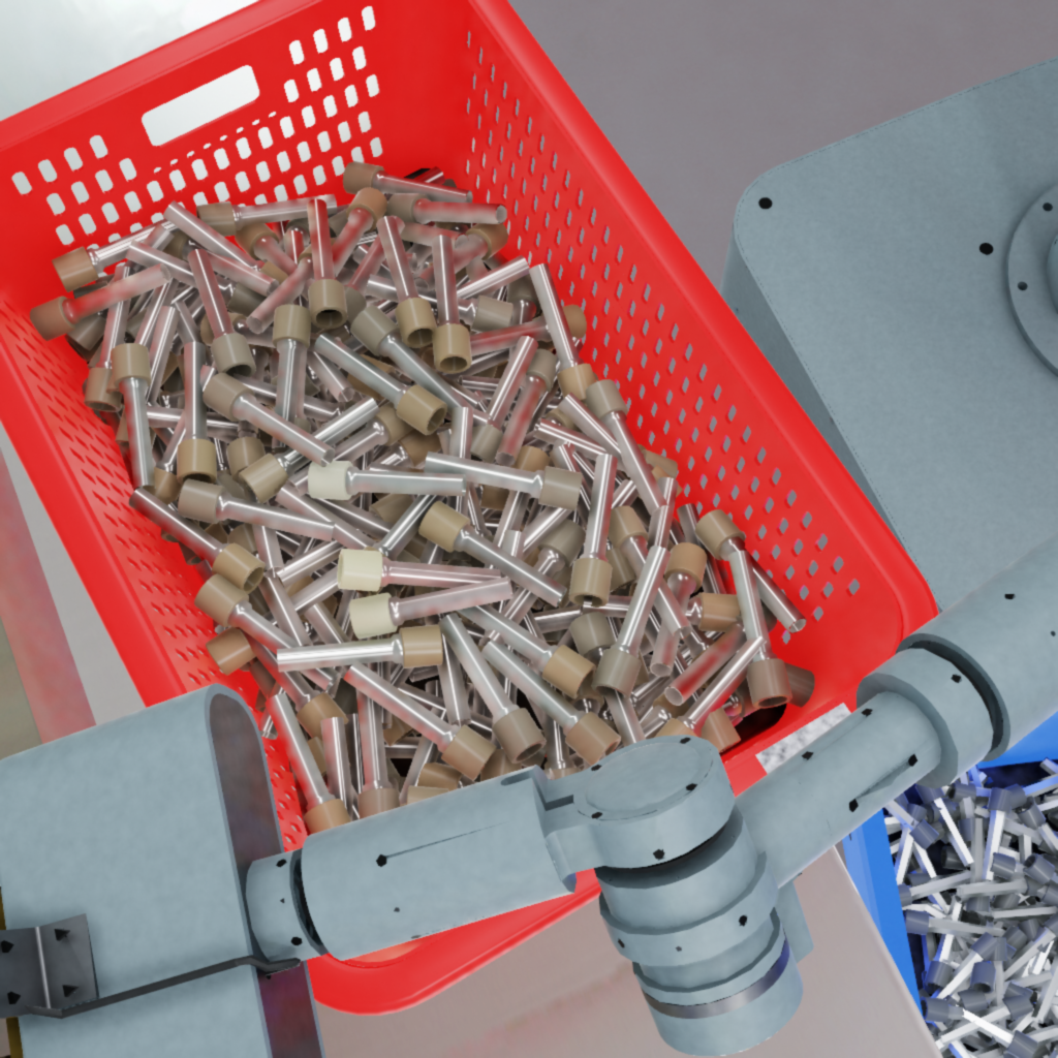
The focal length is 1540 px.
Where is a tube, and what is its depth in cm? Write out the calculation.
Pixel: (212, 504)
Endpoints: (179, 496), (332, 530)
Apparent span = √((332 − 179)² + (530 − 496)²) = 157 px
True span ≈ 8.6 cm
Depth = focal length × true span ÷ apparent span = 1540 × 8.6 ÷ 157 = 84.4 cm
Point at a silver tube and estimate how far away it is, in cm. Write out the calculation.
Pixel: (387, 618)
Endpoints: (351, 620), (511, 587)
Apparent span = √((511 − 351)² + (620 − 587)²) = 163 px
True span ≈ 8.7 cm
Depth = focal length × true span ÷ apparent span = 1540 × 8.7 ÷ 163 = 82.2 cm
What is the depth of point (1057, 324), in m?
1.341
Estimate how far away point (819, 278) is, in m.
1.372
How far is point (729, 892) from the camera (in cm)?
47.8
